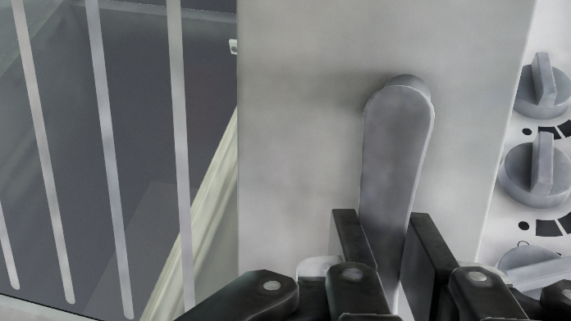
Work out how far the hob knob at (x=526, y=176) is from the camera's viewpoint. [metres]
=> 0.328
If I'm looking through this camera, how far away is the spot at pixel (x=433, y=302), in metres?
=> 0.138
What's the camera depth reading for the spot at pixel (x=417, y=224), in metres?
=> 0.160
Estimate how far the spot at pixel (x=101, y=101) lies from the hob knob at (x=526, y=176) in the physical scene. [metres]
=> 0.239
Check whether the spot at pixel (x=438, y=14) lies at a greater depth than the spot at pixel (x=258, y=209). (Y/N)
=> N
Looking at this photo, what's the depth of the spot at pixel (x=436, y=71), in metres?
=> 0.165
